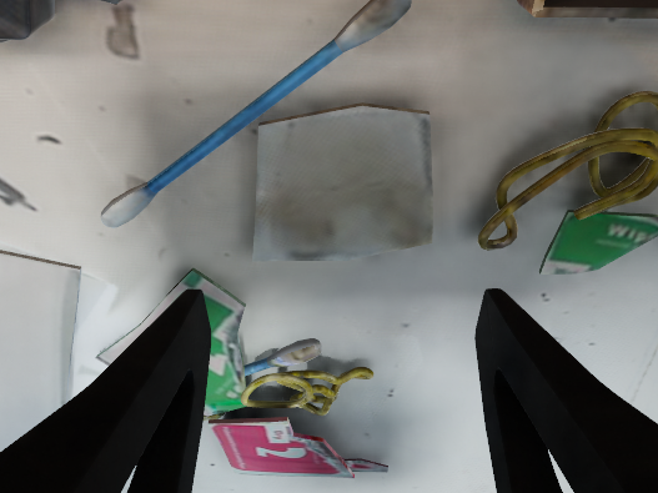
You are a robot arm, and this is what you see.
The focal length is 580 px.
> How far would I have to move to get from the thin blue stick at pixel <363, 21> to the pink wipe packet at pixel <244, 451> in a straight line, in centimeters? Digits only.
13
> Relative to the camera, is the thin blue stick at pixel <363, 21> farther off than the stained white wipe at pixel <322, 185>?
No
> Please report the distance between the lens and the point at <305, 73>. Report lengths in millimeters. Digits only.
111
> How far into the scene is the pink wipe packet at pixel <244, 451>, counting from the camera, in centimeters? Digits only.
18
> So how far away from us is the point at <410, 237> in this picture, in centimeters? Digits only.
14
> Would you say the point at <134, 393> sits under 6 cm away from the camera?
No
